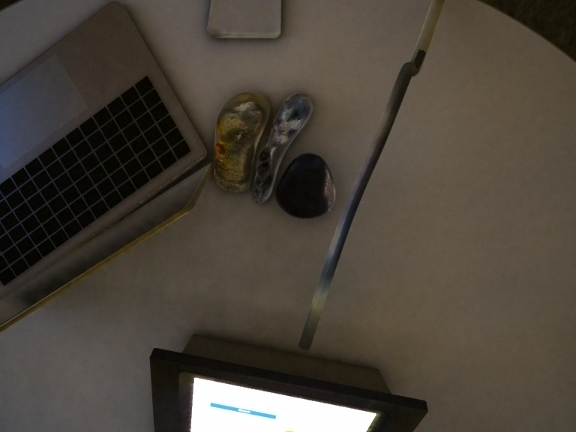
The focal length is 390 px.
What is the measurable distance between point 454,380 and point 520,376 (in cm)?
8.9

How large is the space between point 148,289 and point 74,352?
13.1 centimetres

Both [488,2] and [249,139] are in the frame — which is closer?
[249,139]

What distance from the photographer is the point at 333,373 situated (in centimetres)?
47.1

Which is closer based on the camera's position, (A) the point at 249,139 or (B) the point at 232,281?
(A) the point at 249,139

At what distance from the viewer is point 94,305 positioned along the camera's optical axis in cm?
50.1

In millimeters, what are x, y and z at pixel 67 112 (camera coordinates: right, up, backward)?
(-265, 124, -462)

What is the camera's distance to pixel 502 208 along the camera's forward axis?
19.42 inches

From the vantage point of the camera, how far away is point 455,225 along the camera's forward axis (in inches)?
19.49

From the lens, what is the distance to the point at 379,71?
1.554ft

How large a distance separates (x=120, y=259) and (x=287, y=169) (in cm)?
24.8

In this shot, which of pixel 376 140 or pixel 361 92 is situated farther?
pixel 361 92

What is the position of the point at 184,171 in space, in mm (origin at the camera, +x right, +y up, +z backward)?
(-127, 55, -472)

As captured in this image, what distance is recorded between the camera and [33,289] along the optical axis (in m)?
0.368

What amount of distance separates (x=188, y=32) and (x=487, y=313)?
52.1cm

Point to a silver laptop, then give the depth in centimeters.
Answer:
(75, 128), 46.4 centimeters

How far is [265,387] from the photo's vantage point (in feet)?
1.337

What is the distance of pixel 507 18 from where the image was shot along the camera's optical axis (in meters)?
0.469
